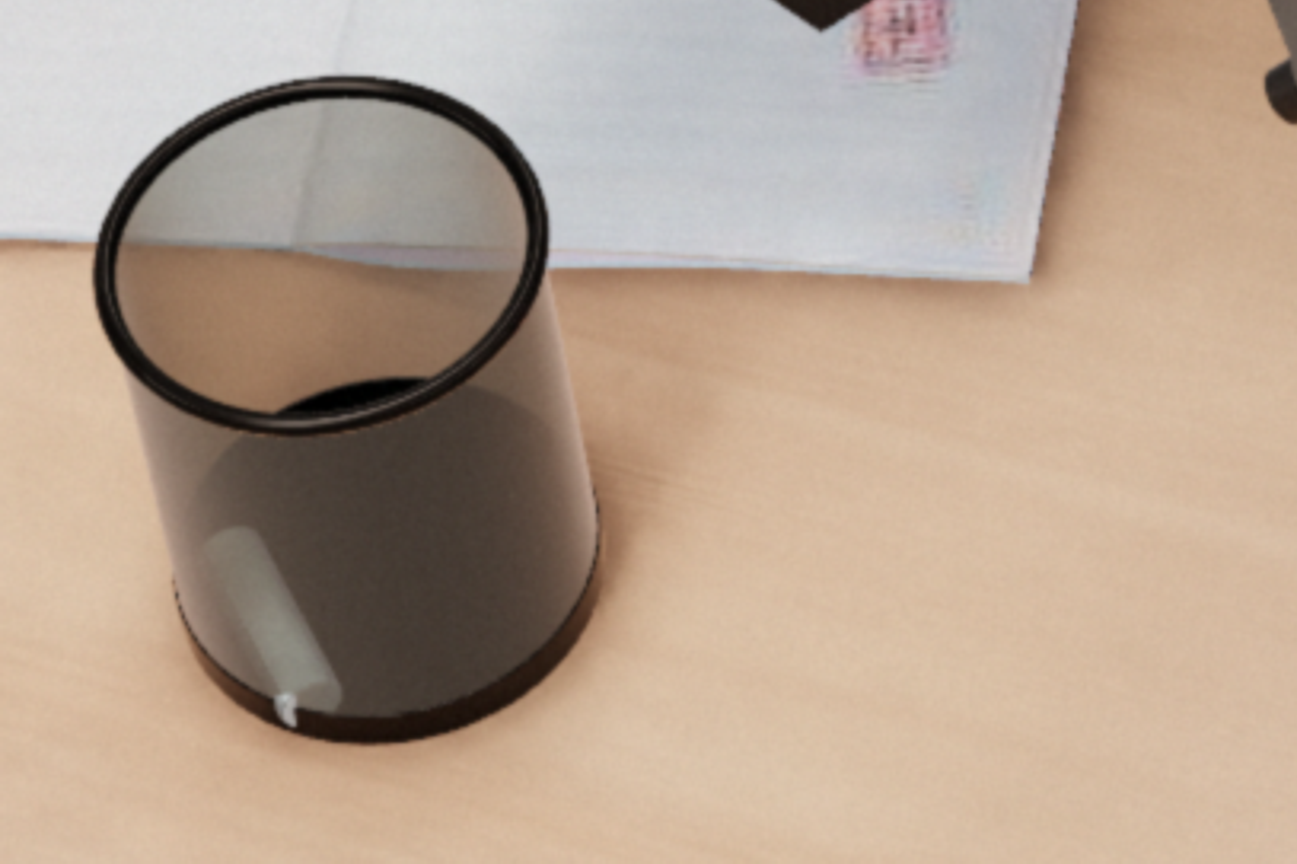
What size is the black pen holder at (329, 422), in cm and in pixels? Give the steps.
Real span ≈ 13.0 cm
Edges: (274, 83), (451, 733)
Apparent span = √((451 - 274)² + (733 - 83)²) = 674 px
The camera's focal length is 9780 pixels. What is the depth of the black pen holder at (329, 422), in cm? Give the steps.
Depth = focal length × real span / apparent span = 9780 × 13.0 / 674 = 188.6 cm
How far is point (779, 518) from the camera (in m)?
1.904
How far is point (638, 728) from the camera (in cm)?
187.3
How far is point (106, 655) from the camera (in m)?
1.894
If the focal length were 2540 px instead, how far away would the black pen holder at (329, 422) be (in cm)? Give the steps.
Depth = focal length × real span / apparent span = 2540 × 13.0 / 674 = 49.0 cm
